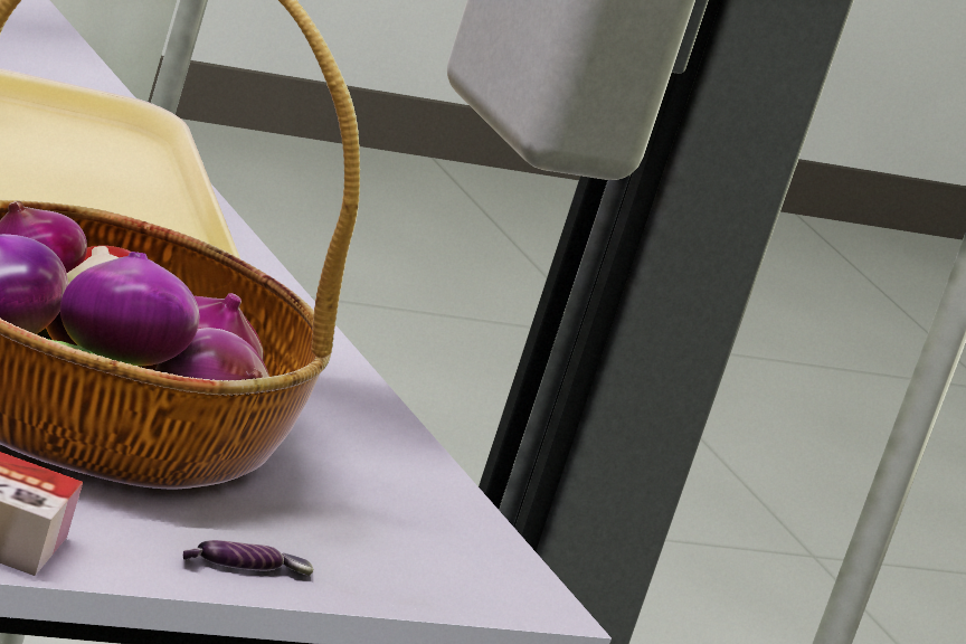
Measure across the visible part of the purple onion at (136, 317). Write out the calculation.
Real size ≈ 7.5 cm
Endpoints: (77, 275), (183, 350)
Apparent size = √((183 - 77)² + (350 - 275)²) = 130 px
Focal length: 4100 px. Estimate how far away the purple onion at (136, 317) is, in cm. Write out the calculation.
Depth = focal length × real size / apparent size = 4100 × 7.5 / 130 = 236.5 cm
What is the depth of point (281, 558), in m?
2.350
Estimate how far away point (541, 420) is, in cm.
296.4
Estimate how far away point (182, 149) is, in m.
2.951
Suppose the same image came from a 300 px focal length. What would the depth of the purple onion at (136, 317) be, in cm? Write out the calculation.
Depth = focal length × real size / apparent size = 300 × 7.5 / 130 = 17.3 cm
